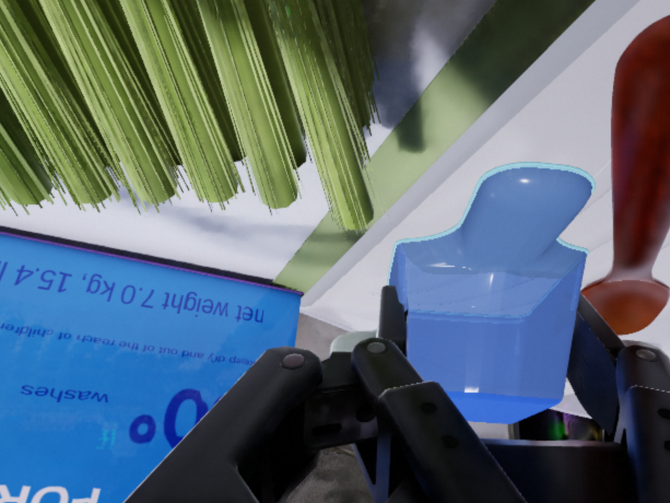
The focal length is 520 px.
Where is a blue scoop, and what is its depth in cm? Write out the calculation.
Position in the image: (471, 297)
Edges: (389, 270), (578, 303)
Span in pixels = √((578 − 389)² + (303 − 270)²) = 192 px
True span ≈ 5.7 cm
Depth = focal length × true span / span in pixels = 520 × 5.7 / 192 = 15.4 cm
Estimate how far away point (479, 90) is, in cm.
11.2
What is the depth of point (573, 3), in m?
0.09
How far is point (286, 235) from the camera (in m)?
0.18
